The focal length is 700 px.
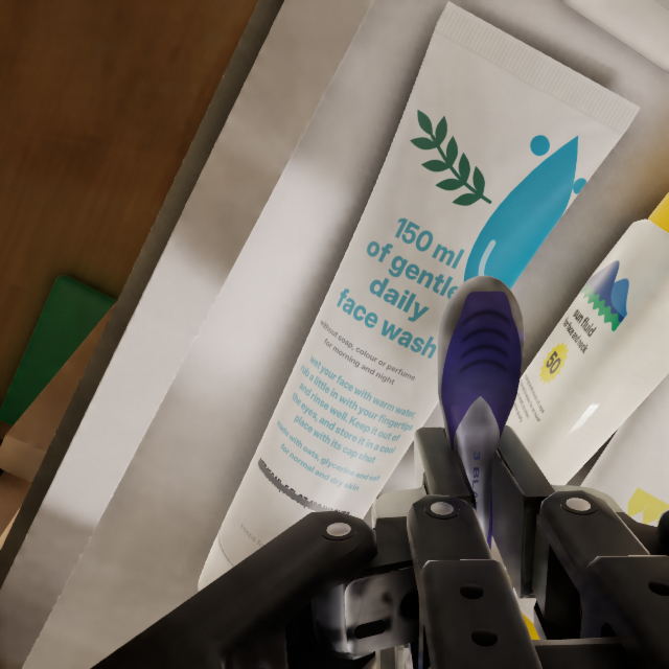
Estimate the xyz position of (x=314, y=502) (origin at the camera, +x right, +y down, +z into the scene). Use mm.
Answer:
(-6, 49, 207)

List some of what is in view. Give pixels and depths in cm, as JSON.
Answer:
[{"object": "razor", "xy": [483, 365], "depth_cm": 14.2}]

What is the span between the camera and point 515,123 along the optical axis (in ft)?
0.61

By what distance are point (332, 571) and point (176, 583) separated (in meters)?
0.18

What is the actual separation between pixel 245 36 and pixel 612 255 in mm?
120

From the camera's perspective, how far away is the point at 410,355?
19.6 cm

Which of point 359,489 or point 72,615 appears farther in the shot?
point 72,615

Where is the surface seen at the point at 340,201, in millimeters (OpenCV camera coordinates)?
(2, -40, 208)

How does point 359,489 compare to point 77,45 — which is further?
point 77,45

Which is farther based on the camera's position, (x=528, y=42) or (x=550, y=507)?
(x=528, y=42)

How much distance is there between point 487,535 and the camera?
0.15 m

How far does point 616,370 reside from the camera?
0.607 ft

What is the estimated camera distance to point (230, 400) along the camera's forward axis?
0.768 ft

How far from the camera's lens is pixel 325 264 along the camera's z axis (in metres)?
0.22

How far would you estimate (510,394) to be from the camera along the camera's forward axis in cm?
14.6

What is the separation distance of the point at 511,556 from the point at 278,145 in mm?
99

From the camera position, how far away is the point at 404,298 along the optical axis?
7.56 inches

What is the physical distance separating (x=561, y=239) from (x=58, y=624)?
233 millimetres
